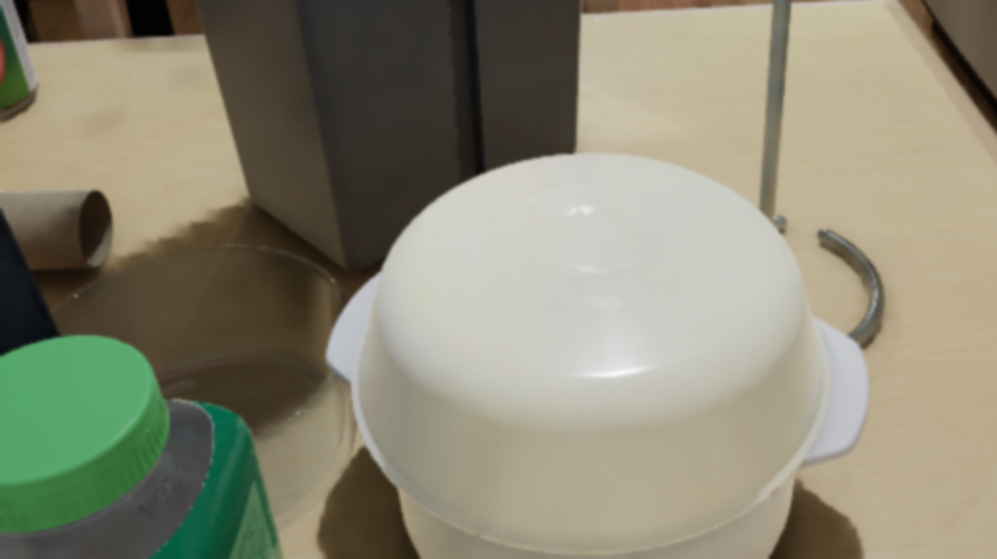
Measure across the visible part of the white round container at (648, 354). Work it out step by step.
Real span: about 18.9 cm
Edge pixels: (354, 354), (827, 354)
Apparent span = 827 - 354 = 473 px
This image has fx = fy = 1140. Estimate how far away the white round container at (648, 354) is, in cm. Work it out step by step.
Distance from the camera = focal length * real span / apparent span = 1140 * 18.9 / 473 = 45.6 cm
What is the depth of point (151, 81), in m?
0.859
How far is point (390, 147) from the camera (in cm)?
64.5
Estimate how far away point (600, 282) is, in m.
0.433
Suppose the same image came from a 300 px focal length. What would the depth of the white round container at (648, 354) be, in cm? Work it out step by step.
Distance from the camera = focal length * real span / apparent span = 300 * 18.9 / 473 = 12.0 cm
